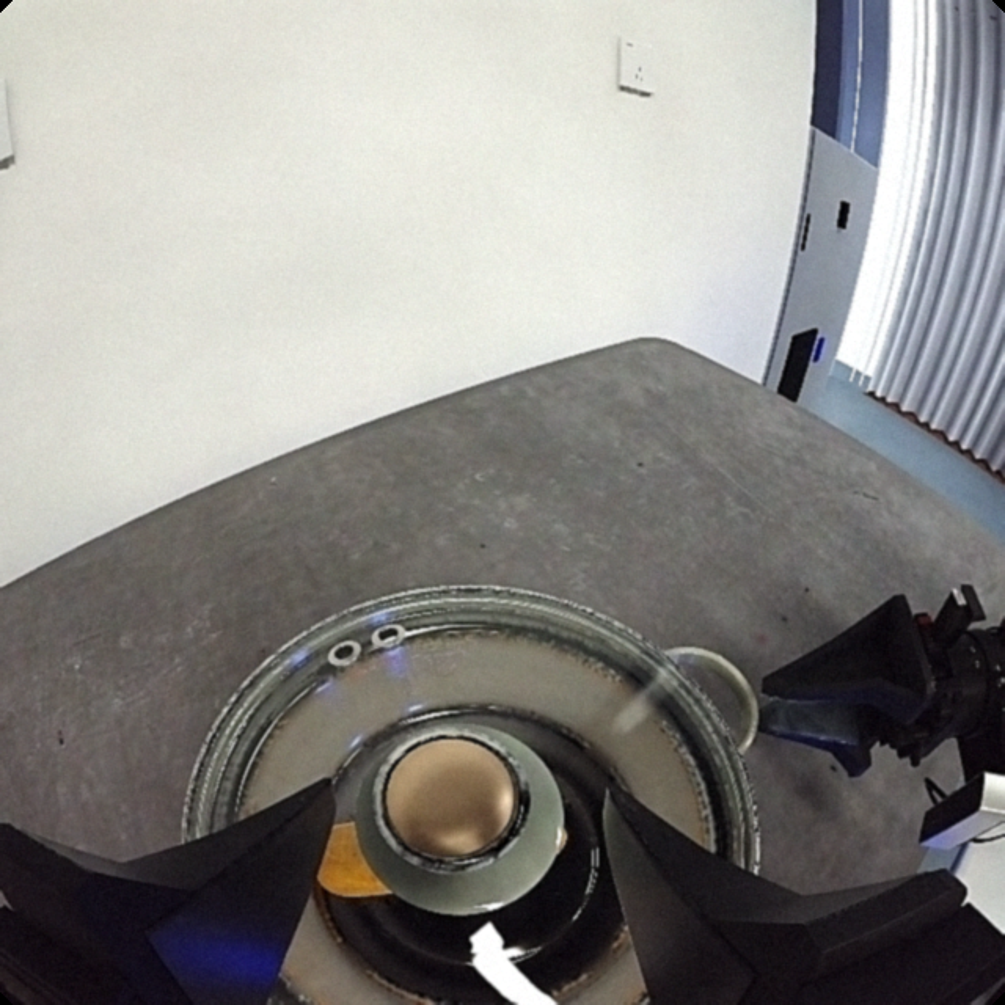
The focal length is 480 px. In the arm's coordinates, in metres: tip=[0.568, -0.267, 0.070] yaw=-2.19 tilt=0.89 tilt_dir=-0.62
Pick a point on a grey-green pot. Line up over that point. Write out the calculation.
Grey-green pot: at (740, 683)
Going straight down, the gripper lands at: (471, 819)
Offset right in the picture ≈ 0.128 m
Offset up in the picture ≈ 0.072 m
Picture right, in the arm's axes = (cos(yaw), sin(yaw)) = (cos(-2.19), sin(-2.19)) = (-0.580, -0.814)
Picture up, in the arm's axes = (-sin(yaw), cos(yaw)) = (0.814, -0.580)
Move = offset right * picture right + offset up * picture up = 0.128 * (-0.580, -0.814) + 0.072 * (0.814, -0.580) = (-0.016, -0.146) m
New position = tip + move = (0.568, -0.267) + (-0.016, -0.146) = (0.552, -0.413) m
Length of the move = sqrt((-0.016)^2 + (-0.146)^2) = 0.147 m
Lined up before moving (within 0.02 m)? 0.147 >= 0.02, so no
